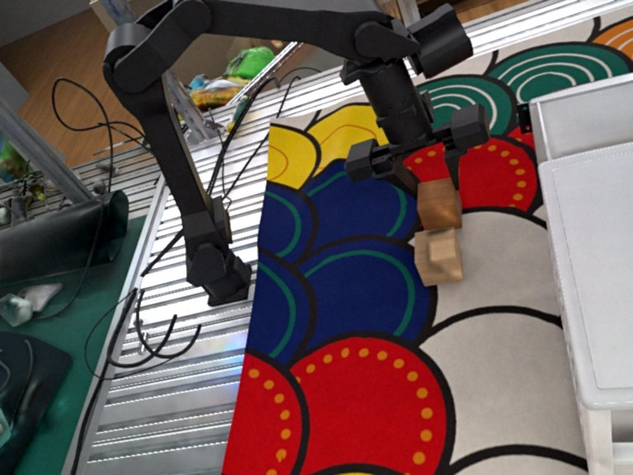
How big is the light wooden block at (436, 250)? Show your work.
True span ≈ 6.9 cm
Endpoints: (434, 229), (441, 283)
Span in pixels = √((441 - 434)² + (283 - 229)²) = 54 px
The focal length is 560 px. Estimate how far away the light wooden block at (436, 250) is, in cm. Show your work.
Distance from the camera = focal length · true span / span in pixels = 560 · 6.9 / 54 = 71.6 cm
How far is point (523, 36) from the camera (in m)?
0.99
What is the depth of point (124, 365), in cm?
75.4
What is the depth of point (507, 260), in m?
0.70
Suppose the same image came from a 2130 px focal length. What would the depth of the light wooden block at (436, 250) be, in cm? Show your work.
Distance from the camera = focal length · true span / span in pixels = 2130 · 6.9 / 54 = 272.2 cm
